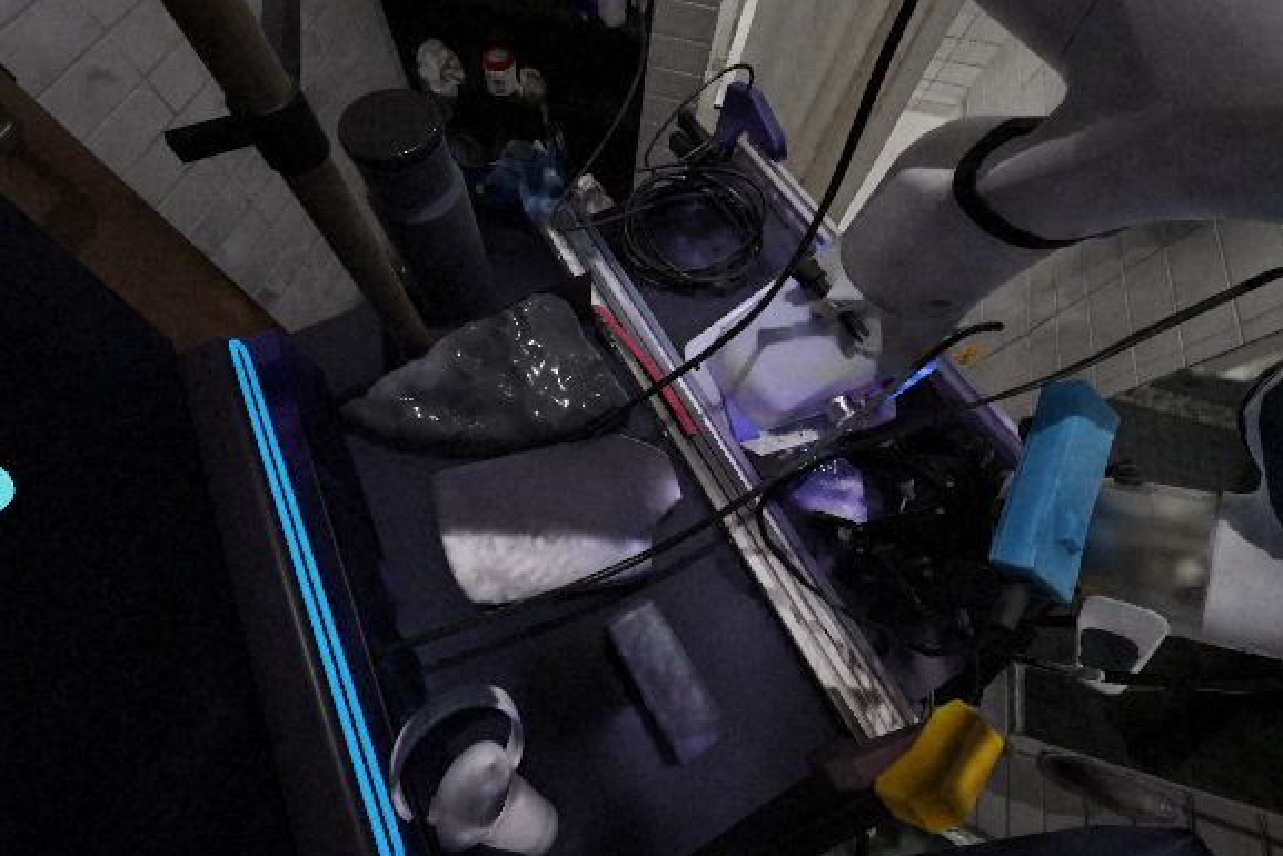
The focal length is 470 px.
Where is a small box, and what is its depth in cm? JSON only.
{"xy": [685, 728], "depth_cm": 31.4}
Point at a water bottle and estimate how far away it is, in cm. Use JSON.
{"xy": [396, 174], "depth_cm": 35.4}
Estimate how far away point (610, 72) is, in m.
1.50
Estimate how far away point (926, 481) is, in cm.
39.2
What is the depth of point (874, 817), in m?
0.33
